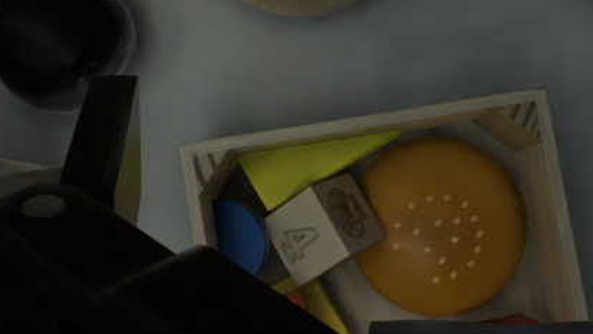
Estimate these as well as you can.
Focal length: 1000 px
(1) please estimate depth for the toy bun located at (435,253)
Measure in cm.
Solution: 39.0 cm
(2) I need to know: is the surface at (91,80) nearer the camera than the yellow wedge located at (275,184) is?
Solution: Yes
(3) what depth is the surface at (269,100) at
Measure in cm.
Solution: 41.7 cm
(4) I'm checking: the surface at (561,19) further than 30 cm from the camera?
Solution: Yes
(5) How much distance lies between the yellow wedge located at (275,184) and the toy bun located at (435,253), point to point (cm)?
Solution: 6.8 cm
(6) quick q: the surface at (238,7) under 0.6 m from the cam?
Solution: Yes
